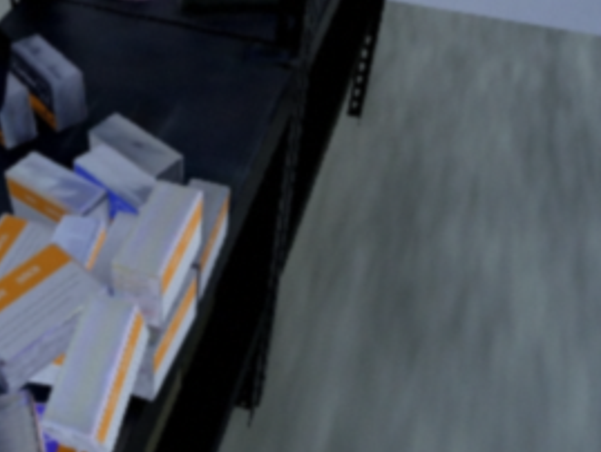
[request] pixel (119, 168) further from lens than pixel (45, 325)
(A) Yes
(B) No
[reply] (A) Yes
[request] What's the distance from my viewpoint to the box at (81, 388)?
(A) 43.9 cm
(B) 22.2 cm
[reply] (A) 43.9 cm
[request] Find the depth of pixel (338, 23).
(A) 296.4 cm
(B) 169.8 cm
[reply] (B) 169.8 cm
